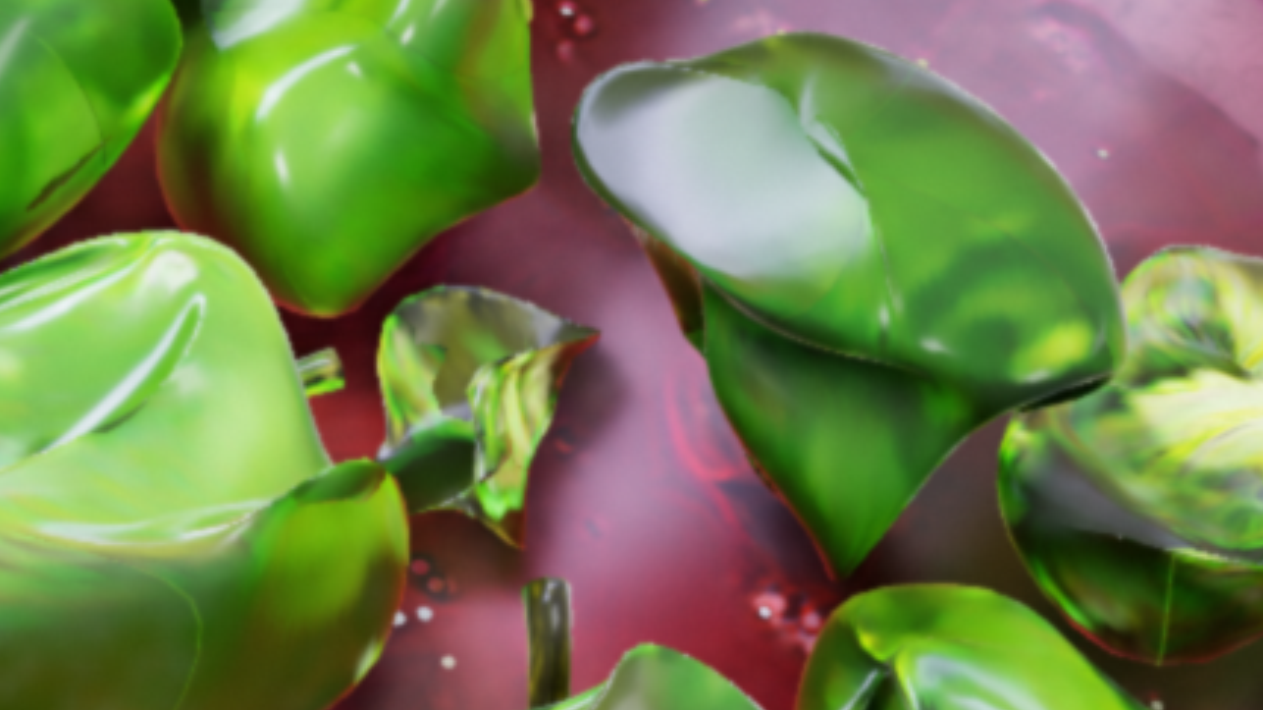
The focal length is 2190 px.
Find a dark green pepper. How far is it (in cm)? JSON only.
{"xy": [855, 363], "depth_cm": 40.8}
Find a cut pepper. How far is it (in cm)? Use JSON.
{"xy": [1196, 478], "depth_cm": 43.9}
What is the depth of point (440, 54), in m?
0.438
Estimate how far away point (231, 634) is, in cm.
35.7
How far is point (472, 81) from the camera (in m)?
0.450
